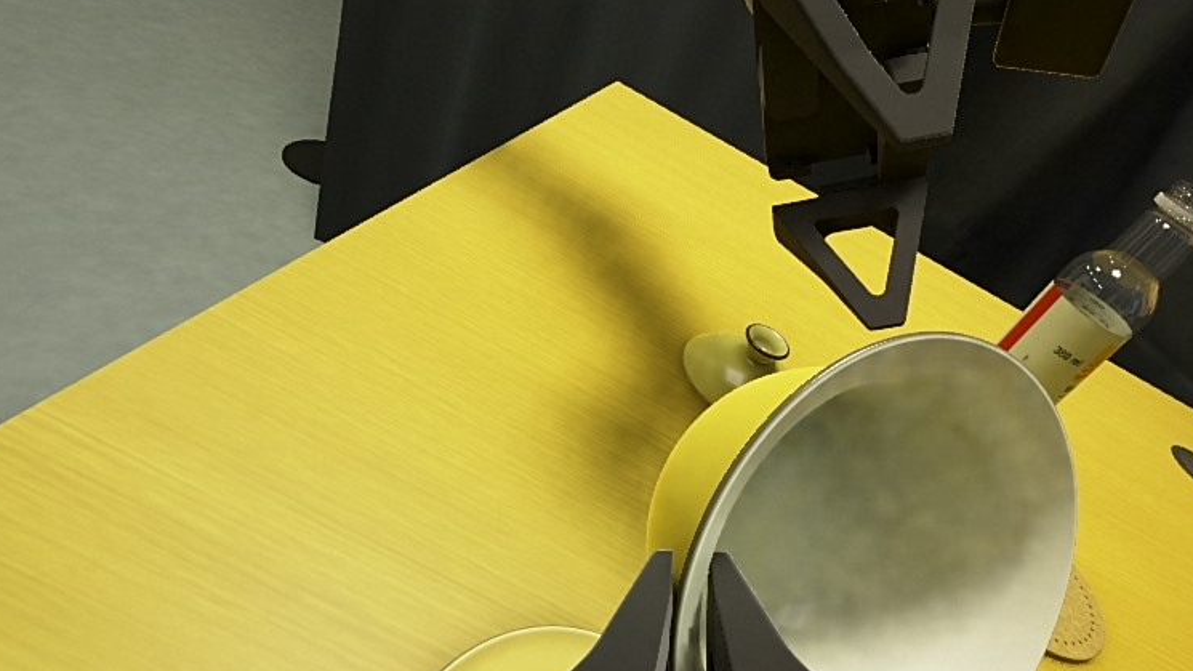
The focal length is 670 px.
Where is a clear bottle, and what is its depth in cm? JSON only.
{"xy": [1080, 321], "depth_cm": 43.3}
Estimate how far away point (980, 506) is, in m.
0.14
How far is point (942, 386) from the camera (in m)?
0.12
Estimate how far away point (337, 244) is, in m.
0.33
